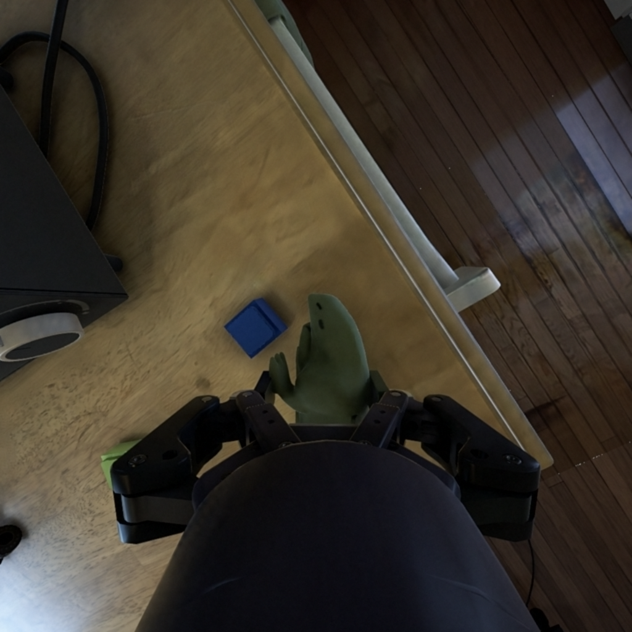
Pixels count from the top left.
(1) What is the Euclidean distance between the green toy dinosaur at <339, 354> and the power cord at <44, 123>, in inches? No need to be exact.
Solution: Around 11 inches, point to point.
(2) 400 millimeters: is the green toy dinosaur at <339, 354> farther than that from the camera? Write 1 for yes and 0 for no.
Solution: 0
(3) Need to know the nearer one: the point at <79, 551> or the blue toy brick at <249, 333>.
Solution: The blue toy brick at <249, 333> is the nearer one.
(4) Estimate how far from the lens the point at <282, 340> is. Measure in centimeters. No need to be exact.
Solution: Roughly 24 centimeters.
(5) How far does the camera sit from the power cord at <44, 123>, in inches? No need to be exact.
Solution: 9 inches, roughly.
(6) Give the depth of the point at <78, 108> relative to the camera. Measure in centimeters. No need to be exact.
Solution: It's 24 centimeters away.
